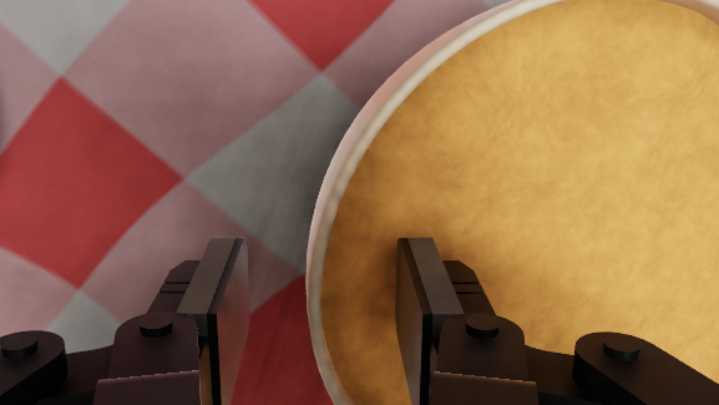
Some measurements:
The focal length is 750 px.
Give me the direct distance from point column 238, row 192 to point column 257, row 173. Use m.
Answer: 0.007 m
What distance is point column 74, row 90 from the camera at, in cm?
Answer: 17.0 cm
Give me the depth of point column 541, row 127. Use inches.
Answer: 6.1 in
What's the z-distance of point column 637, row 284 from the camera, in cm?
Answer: 17.2 cm
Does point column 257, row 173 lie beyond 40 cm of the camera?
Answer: nope
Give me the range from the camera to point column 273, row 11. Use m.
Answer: 0.176 m
